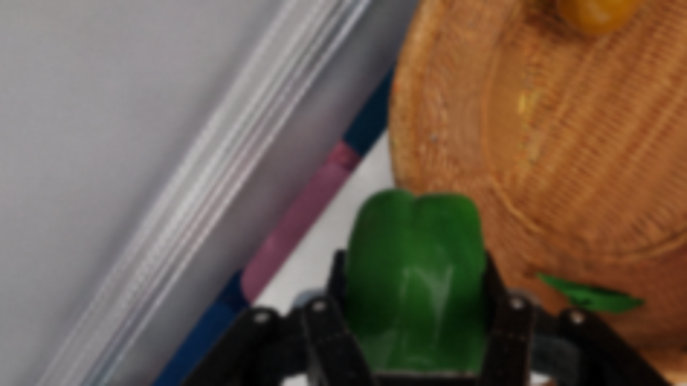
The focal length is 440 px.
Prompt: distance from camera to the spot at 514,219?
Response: 12.3 in, roughly.

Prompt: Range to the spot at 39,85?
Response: That's 14.4 in.

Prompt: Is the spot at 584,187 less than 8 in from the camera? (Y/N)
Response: N.

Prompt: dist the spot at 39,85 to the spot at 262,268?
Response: I get 16.8 in.

